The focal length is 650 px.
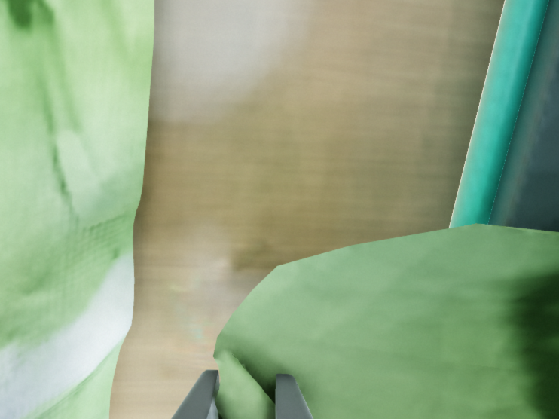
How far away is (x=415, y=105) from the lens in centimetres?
18.7

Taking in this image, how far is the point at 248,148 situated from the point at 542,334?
93 mm

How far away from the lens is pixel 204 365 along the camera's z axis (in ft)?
0.675

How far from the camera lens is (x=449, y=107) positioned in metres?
0.189

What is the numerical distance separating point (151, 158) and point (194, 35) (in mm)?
35

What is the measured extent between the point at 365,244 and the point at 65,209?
0.065 meters

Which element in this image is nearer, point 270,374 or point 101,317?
point 270,374

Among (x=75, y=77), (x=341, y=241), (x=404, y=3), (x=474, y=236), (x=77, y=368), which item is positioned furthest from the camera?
(x=341, y=241)

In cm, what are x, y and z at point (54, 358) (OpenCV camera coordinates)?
(-5.2, 3.4, 15.0)

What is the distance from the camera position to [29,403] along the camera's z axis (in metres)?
0.146

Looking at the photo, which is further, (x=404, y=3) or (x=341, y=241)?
(x=341, y=241)

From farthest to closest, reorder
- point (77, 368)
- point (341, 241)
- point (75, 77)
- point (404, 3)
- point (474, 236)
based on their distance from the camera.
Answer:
point (341, 241)
point (404, 3)
point (77, 368)
point (75, 77)
point (474, 236)

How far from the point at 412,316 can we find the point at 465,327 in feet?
0.034

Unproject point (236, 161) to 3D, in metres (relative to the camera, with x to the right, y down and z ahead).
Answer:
(-0.012, -0.014, 0.183)

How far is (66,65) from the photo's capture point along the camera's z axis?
12.1cm

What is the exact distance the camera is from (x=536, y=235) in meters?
0.100

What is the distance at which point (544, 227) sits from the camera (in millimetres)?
148

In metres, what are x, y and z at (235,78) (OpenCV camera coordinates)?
(-0.012, -0.035, 0.175)

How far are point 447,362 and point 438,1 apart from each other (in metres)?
0.101

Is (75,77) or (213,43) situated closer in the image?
(75,77)

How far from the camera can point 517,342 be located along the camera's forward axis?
12.4cm

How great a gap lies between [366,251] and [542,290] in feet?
0.104

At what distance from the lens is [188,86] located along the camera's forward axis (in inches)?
6.81
